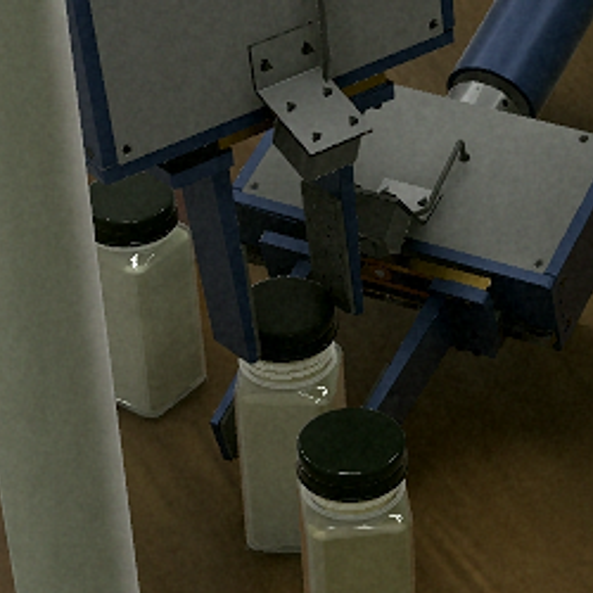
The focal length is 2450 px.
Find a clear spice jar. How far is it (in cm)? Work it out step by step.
Position in the image: (354, 570)
Opposite edges: (304, 583), (414, 578)
Apparent size = √((414 - 304)² + (583 - 578)²) = 110 px
True size ≈ 4.1 cm
Depth = focal length × true size / apparent size = 2450 × 4.1 / 110 = 91.3 cm
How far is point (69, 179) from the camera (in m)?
0.351
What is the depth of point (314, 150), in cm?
85.7
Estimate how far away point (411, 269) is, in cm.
101.6
